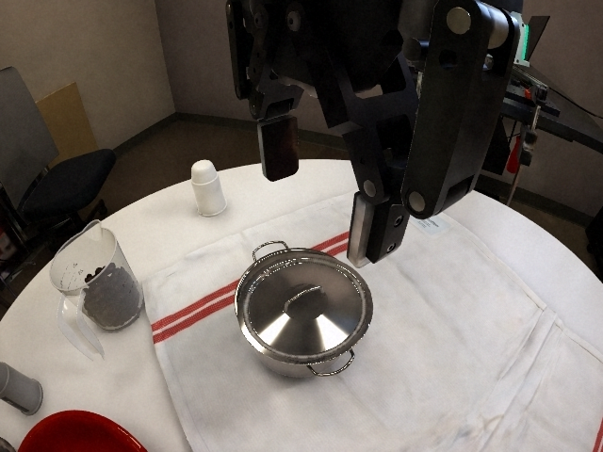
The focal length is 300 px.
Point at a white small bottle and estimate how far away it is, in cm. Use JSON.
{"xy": [206, 178], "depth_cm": 36.2}
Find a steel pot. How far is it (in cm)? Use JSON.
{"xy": [272, 255], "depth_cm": 25.1}
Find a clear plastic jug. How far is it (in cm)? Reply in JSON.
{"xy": [113, 312], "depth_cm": 24.3}
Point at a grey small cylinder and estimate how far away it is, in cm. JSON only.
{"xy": [13, 386], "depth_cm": 16.0}
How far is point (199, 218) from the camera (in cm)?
39.5
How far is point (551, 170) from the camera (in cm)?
132.4
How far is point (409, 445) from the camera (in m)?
0.183
